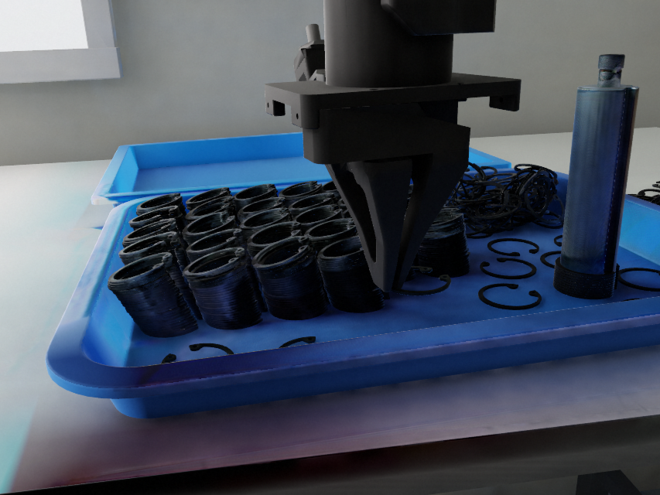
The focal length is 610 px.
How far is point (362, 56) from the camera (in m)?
0.249
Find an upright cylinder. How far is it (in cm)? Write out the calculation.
Pixel: (599, 214)
Edges: (585, 272), (612, 54)
Size in the image = sqrt((612 - 585)^2 + (272 - 54)^2) = 220 px
True size ≈ 12.1 cm
Depth = focal length * true size / size in the image = 610 * 12.1 / 220 = 33.5 cm
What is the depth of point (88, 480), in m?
0.229
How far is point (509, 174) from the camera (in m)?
0.499
